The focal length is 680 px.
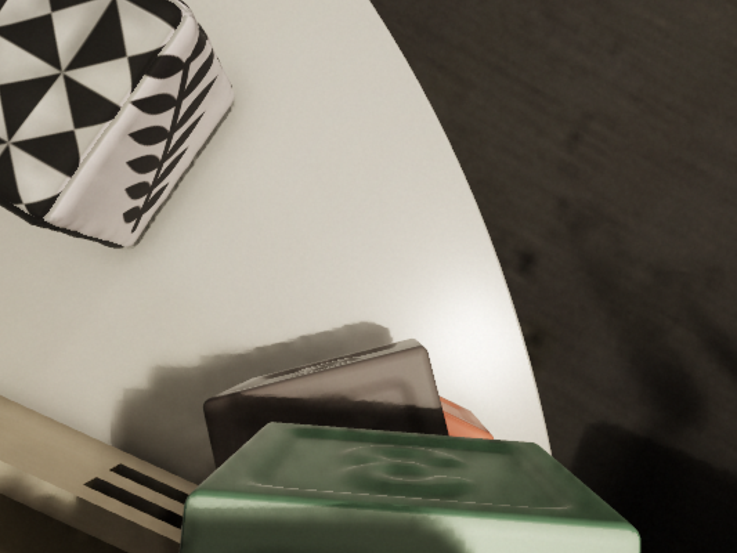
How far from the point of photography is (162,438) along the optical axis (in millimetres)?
264

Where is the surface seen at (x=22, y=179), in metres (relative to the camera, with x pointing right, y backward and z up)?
(-0.095, -0.186, 0.027)

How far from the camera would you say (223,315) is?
0.27 meters

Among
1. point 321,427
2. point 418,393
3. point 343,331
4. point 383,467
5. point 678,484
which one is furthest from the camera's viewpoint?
point 678,484

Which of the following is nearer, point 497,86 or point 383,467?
point 383,467

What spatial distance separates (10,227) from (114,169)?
94mm

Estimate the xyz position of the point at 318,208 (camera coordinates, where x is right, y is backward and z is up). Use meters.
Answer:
(-0.020, -0.267, 0.027)

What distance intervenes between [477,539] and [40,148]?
0.16m

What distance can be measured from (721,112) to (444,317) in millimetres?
906

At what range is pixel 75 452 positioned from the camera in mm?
243

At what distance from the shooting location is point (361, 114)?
26.9cm

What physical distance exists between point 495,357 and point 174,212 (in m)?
0.14

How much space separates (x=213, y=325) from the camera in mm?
266

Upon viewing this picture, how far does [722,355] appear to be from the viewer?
95.8cm

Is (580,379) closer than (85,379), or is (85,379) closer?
(85,379)

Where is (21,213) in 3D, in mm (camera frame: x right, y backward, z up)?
(-96, -190, 18)

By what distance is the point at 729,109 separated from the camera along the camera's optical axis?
3.208ft

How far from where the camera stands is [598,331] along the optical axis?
965 millimetres

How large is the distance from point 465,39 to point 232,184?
2.682 ft

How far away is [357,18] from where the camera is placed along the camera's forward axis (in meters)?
0.27

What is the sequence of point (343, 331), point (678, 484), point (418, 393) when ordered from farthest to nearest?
point (678, 484) > point (343, 331) > point (418, 393)

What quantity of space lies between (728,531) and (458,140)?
66.7 cm

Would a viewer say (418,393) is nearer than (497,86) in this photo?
Yes
